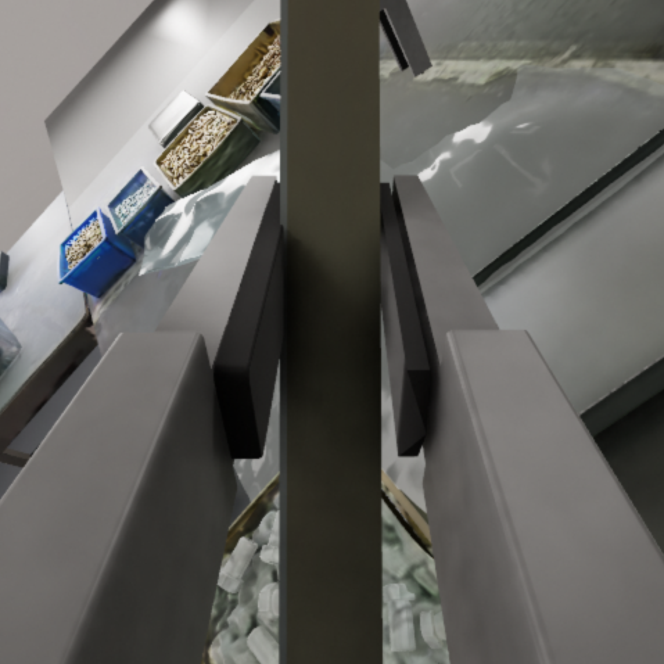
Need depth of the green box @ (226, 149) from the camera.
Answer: 640 mm
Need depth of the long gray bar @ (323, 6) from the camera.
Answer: 60 mm
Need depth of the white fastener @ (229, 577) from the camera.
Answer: 265 mm
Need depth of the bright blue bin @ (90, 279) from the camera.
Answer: 702 mm
